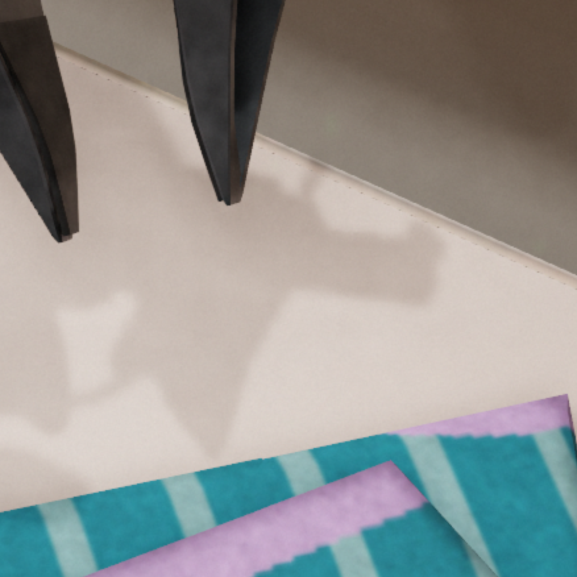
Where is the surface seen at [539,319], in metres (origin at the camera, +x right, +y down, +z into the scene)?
(0.054, 0.007, 0.819)

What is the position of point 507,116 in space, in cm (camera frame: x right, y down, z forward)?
(6.9, -5.4, 120.1)

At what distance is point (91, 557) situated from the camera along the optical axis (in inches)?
29.82

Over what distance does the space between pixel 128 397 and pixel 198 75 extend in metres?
0.092

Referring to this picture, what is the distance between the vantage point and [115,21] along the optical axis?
1.266m

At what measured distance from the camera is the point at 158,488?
772 mm

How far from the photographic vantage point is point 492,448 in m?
0.783

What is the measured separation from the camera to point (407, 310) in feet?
2.685

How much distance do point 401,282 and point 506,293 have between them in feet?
0.076

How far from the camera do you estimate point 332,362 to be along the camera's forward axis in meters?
0.807

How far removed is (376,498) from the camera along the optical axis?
0.767 m

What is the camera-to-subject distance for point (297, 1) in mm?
1214

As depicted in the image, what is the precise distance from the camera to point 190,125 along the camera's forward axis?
849 mm

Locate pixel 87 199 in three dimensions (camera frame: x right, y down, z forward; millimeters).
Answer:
(-44, -20, 833)
